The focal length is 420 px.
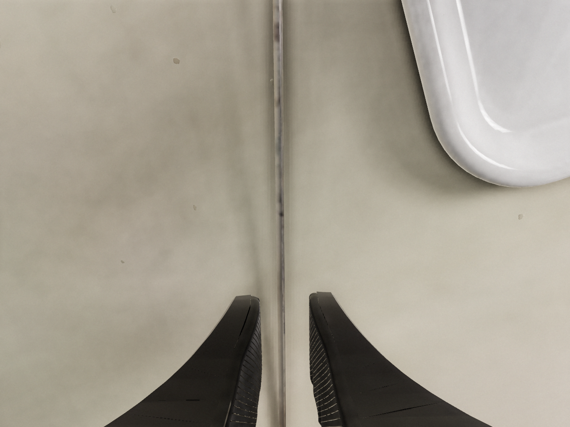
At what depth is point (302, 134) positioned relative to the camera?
138 mm

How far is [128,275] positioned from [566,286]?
0.529 feet

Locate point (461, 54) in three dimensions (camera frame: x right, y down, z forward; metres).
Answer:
(0.053, -0.048, 0.125)

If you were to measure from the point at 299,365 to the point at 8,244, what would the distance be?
0.379 feet

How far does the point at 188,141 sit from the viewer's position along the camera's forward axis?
138 mm

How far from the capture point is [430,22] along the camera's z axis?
0.383ft

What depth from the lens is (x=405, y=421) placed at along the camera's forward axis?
0.201 ft

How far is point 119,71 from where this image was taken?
13.2 centimetres

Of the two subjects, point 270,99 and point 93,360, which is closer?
point 270,99

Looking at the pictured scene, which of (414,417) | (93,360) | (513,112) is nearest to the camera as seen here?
(414,417)

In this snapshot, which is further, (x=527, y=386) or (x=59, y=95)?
(x=527, y=386)

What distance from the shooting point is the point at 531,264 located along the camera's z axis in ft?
0.50

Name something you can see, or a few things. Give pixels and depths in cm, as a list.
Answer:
- metal skewer (280, 183): 13.4 cm

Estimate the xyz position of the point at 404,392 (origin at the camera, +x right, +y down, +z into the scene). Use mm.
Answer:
(20, 31, 71)

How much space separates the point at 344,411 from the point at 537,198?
117 millimetres

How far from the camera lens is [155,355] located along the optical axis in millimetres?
161

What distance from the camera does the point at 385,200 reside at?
0.14m

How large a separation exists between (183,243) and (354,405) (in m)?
0.10
